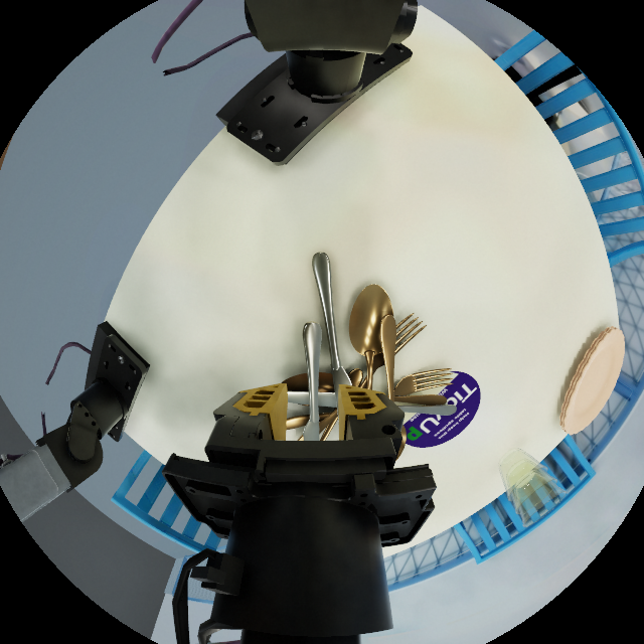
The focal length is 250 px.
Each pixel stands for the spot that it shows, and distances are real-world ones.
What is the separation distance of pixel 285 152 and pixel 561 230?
1.156 ft

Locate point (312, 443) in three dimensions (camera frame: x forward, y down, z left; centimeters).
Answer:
(8.1, 4.3, 0.3)

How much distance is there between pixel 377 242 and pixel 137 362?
29.7cm

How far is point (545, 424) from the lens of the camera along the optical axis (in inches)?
11.83

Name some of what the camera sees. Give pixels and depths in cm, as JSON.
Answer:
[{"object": "copper spoon", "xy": [371, 313], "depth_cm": 23.8}, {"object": "blue chair", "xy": [495, 519], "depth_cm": 52.1}, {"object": "silver knife", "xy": [311, 428], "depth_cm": 25.3}, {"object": "pink plate", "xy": [598, 378], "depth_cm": 25.9}]

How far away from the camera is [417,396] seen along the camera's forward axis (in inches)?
10.45

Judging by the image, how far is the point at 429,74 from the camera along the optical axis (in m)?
0.159

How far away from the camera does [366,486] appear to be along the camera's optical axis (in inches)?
2.53

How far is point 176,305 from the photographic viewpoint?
23.9cm

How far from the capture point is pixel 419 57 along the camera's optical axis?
15.1 cm

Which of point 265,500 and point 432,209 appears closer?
point 265,500

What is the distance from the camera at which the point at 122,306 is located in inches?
9.39

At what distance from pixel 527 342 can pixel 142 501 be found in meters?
0.781

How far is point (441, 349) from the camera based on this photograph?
253 millimetres

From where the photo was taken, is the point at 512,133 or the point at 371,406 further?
the point at 512,133

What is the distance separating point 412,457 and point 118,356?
0.409 meters

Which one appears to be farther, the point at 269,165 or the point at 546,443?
the point at 546,443

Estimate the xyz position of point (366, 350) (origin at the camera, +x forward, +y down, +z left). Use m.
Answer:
(0.244, 0.029, -0.045)
